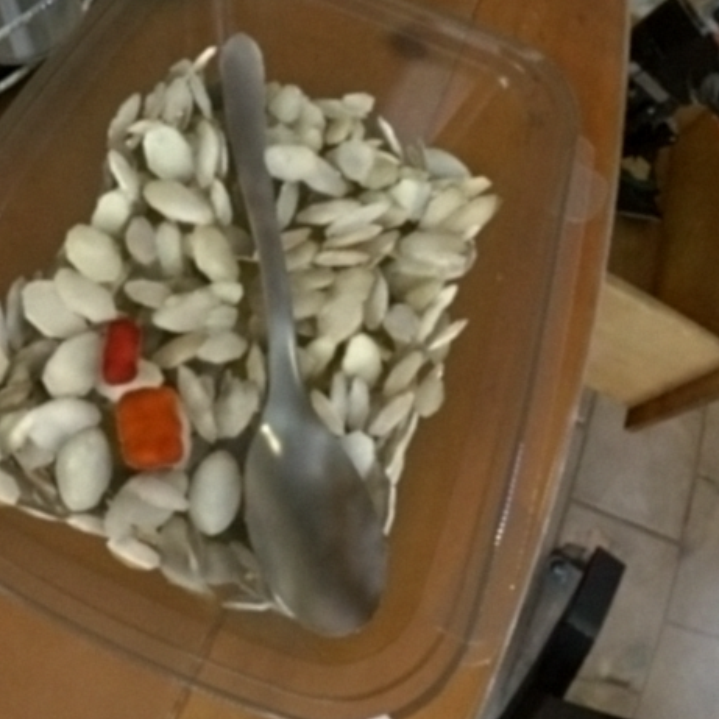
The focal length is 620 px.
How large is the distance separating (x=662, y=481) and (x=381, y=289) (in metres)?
1.246

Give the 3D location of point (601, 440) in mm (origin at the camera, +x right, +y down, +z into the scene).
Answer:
(490, 165, 1196)

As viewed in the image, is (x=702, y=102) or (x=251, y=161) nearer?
(x=251, y=161)

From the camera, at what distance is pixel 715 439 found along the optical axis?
1264mm

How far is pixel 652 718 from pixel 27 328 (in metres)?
1.350

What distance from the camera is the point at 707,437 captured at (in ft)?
4.135

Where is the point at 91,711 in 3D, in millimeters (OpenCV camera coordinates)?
(-72, 100, 144)

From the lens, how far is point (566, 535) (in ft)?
3.666

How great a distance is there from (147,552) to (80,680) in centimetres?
6.6

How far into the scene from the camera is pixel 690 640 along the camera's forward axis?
1104 millimetres

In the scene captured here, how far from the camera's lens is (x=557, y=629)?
37.28 inches

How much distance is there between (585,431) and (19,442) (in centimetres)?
120.5

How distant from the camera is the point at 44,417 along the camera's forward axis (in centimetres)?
12.1

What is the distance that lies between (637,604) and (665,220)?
84.0 cm

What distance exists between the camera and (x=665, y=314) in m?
0.398

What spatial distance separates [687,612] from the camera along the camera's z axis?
3.679 ft

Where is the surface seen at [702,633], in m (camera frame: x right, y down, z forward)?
(0.743, 0.583, 1.114)

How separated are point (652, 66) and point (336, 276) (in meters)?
0.352

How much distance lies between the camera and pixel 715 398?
1.381 feet

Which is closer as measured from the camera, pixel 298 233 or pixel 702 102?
pixel 298 233
